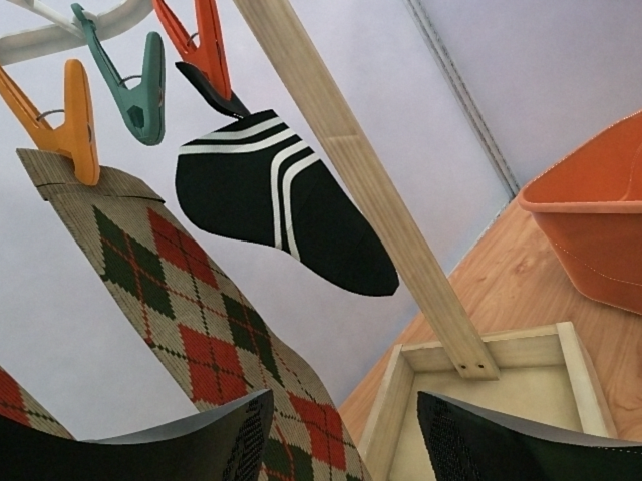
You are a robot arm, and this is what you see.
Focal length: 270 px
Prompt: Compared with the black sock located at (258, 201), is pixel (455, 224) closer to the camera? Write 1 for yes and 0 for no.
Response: 0

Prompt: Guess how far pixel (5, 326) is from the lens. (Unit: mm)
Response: 343

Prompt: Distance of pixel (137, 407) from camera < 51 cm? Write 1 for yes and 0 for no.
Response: 1

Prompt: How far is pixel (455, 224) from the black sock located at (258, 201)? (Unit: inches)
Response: 26.6

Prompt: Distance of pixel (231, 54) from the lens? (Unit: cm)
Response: 50.9

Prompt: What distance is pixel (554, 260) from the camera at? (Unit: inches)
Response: 18.2

